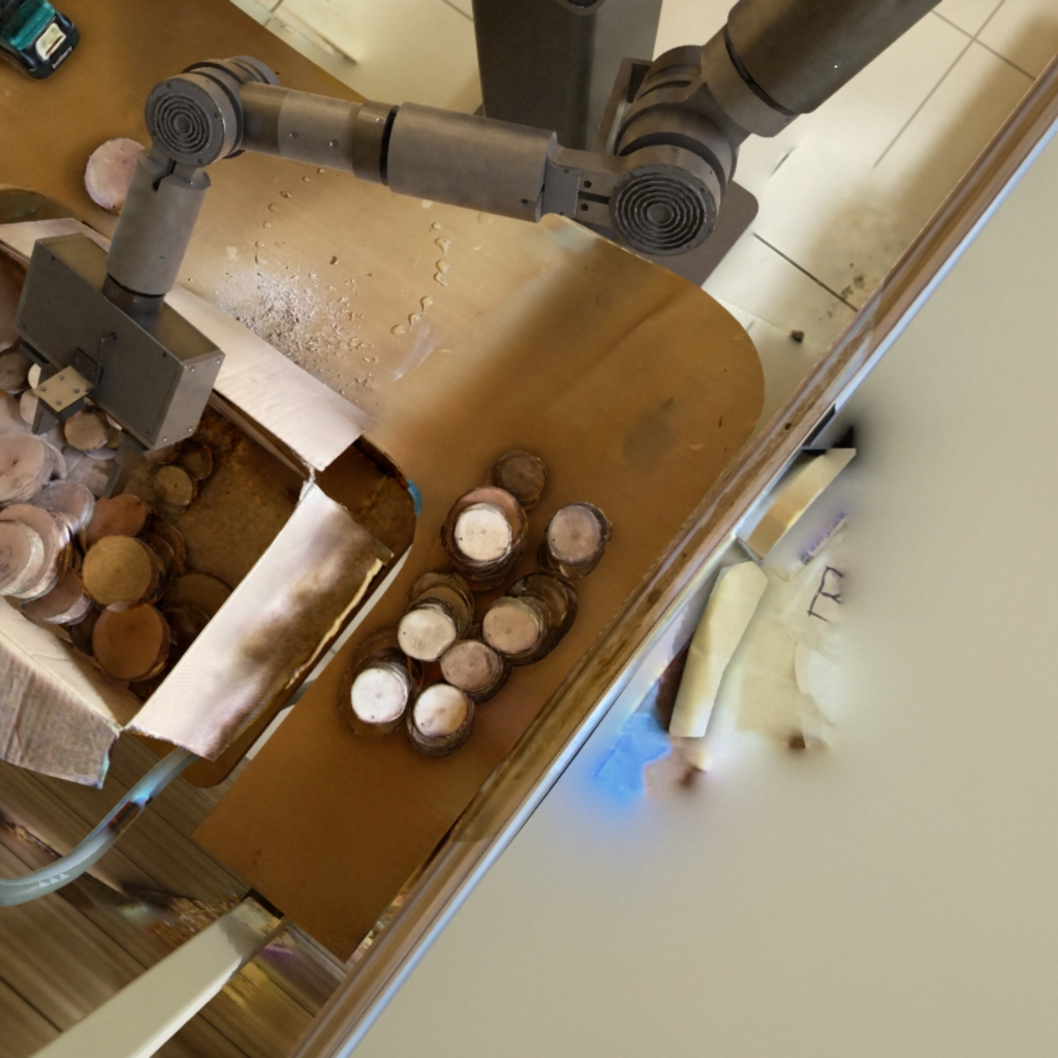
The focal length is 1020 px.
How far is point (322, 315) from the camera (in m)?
0.914
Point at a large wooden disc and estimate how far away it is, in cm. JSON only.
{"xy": [129, 644], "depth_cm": 86.6}
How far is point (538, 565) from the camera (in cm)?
87.8
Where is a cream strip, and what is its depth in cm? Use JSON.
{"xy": [701, 683], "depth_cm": 71.9}
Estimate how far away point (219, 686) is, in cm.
83.1
